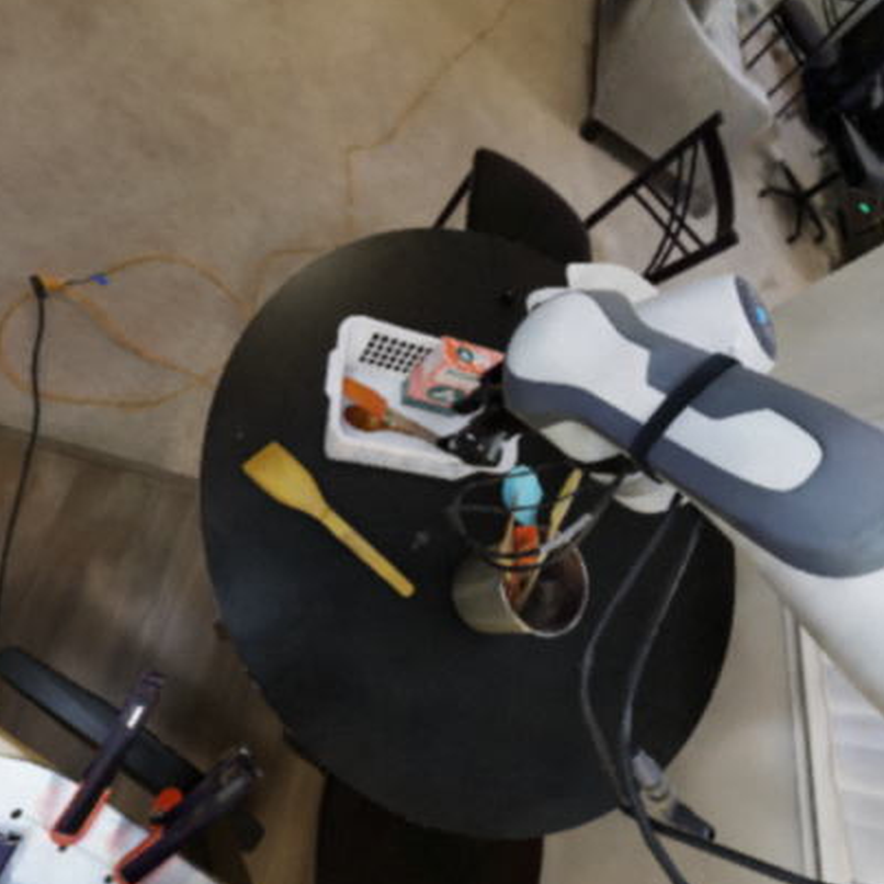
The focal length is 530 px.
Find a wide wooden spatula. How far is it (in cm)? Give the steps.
Pixel: (303, 492)
Endpoints: (256, 454), (414, 589)
Size in pixels = √((414 - 256)² + (589 - 454)²) = 208 px
Physical size ≈ 29.4 cm
Distance from the camera = focal length × physical size / size in pixels = 530 × 29.4 / 208 = 74.9 cm
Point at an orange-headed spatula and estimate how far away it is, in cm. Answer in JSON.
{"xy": [371, 400], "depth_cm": 77.5}
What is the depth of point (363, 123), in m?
2.002
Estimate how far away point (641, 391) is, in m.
0.263
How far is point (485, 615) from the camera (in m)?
0.745
